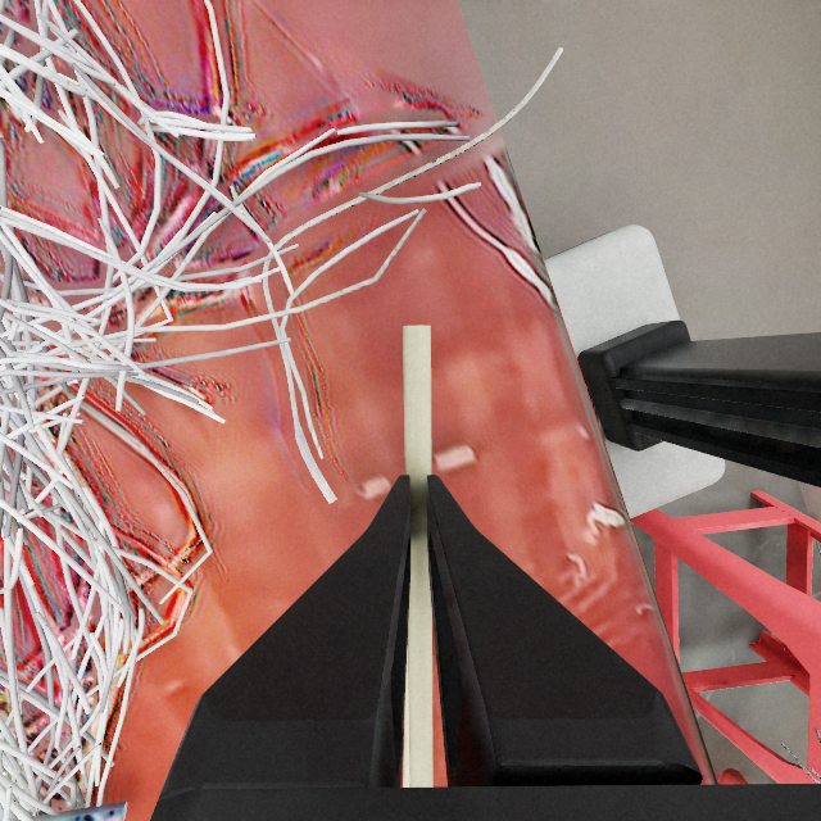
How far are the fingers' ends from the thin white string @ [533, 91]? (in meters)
about 0.162 metres

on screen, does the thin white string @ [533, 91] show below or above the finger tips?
above

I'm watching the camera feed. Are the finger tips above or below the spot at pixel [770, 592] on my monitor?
above

